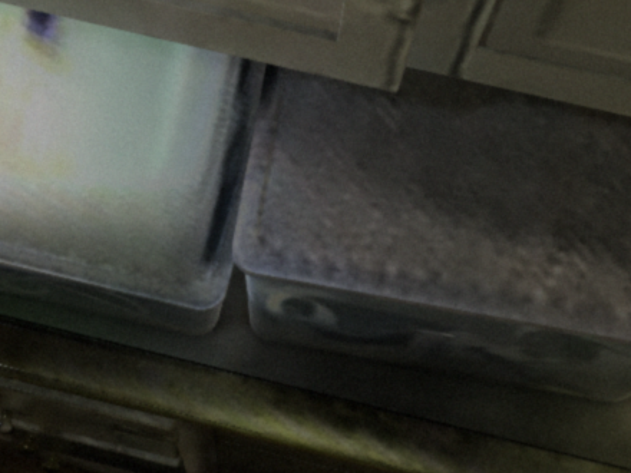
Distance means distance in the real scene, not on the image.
Prompt: Measure how far the point at <134, 424> and the point at <126, 181> are from each other. Round it. Reply in plain English.
Response: The distance is about 32cm.

Prompt: Which one is farther, camera-wise: the point at <134, 424> or the point at <459, 230>? Reply in plain English.
Response: Farther: the point at <134, 424>

Prompt: Guess how far the point at <266, 168> is from the lens. Round it. Reply in plain English.
Response: Close to 84cm.

Prompt: Distance, the point at <266, 168> to the point at <387, 132>? Round it. Reply in plain English.
Response: About 11cm, straight-line.

